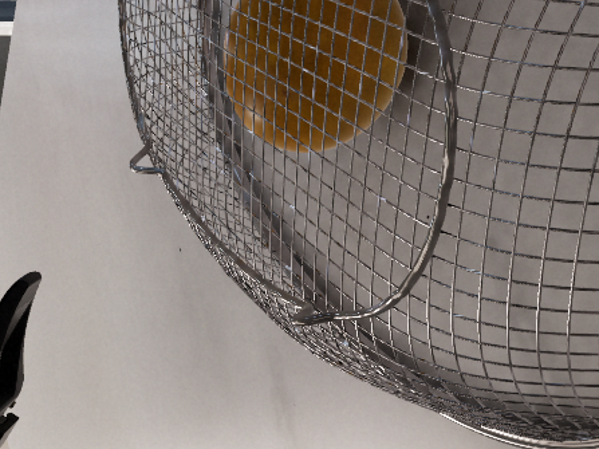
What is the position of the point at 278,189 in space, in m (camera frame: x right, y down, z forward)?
(-0.009, -0.015, 0.393)

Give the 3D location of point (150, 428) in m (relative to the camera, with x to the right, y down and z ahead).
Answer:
(-0.096, 0.131, 0.592)

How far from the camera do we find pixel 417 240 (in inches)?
12.08

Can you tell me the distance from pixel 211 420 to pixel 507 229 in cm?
27.3

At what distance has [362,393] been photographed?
1.147 ft

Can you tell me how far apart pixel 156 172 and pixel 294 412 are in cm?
13.0

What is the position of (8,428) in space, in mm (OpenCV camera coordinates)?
(-145, 102, 459)

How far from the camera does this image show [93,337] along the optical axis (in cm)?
69.1

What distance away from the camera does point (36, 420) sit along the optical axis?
0.924 metres

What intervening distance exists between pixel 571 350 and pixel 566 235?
0.031 metres

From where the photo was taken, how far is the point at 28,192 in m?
0.825

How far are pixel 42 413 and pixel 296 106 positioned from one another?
0.703 meters

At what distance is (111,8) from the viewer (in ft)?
1.832

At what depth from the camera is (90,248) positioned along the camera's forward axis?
0.667m

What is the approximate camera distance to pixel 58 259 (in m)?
0.758

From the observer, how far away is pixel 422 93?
0.295 metres
